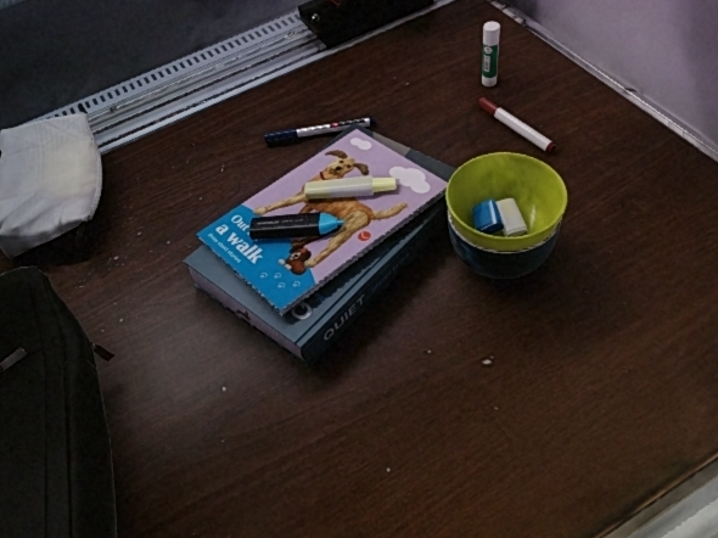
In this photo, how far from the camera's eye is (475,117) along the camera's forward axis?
851 mm

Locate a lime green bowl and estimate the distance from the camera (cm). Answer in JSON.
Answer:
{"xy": [491, 178], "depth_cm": 69.8}

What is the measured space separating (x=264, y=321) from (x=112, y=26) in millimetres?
688

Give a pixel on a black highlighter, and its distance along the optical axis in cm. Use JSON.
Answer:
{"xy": [281, 227], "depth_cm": 69.0}

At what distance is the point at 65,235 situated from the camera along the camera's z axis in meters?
0.81

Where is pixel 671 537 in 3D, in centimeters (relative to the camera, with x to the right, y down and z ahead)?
(25.0, 21.5, 54.1)

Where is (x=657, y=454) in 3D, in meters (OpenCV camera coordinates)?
(0.249, 0.155, 0.564)

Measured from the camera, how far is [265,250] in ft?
2.26

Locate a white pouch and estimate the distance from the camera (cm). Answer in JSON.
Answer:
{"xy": [38, 199], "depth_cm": 77.8}

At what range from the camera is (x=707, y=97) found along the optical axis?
32.33 inches

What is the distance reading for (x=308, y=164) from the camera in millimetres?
771

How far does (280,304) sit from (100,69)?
0.59 m

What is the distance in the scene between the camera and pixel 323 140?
85.8cm

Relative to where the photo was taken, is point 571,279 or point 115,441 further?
point 571,279

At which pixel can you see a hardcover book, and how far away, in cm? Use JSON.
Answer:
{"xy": [213, 274], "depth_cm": 68.8}

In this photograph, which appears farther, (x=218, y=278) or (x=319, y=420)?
(x=218, y=278)

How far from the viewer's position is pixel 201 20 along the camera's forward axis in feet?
3.49

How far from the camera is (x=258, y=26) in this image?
103.3cm

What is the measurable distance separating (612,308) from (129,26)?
85.2 cm

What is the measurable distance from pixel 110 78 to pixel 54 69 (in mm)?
103

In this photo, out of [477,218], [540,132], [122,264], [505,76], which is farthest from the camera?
[505,76]
